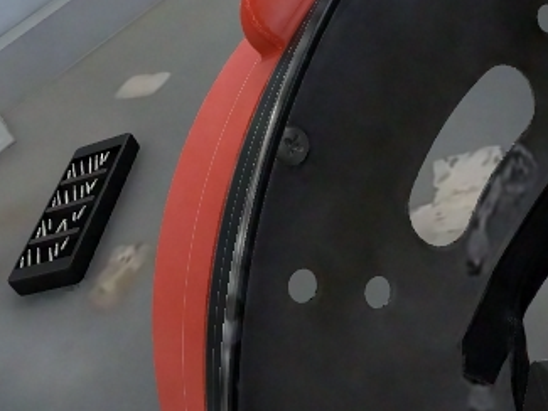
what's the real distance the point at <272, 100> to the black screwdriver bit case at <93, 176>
18.8 inches.
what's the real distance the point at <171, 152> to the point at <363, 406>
17.7 inches.
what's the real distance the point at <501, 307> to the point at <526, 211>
0.9 inches.
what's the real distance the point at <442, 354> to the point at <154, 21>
27.9 inches.
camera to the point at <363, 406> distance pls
6.3 inches.
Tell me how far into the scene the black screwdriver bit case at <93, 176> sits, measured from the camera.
23.0 inches.
